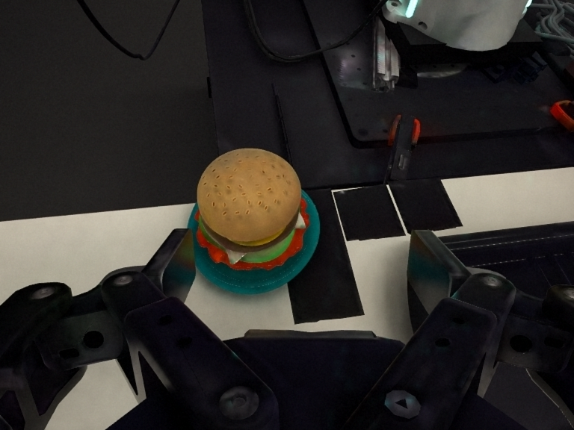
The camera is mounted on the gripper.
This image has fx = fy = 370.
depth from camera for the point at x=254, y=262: It's about 9 inches away.
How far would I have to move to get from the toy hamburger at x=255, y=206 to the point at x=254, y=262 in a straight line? About 2 inches, straight-line.
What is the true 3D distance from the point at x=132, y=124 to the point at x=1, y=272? 47 inches or so.
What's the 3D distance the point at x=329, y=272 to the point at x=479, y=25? 13 inches or so.
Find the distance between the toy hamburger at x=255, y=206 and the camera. The toy hamburger at x=255, y=206 sits about 8 inches away.
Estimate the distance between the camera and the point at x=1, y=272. I'd say 10 inches.
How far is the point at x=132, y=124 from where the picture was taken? It's roughly 53 inches from the lens.
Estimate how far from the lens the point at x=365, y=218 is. I'd estimate 12 inches.
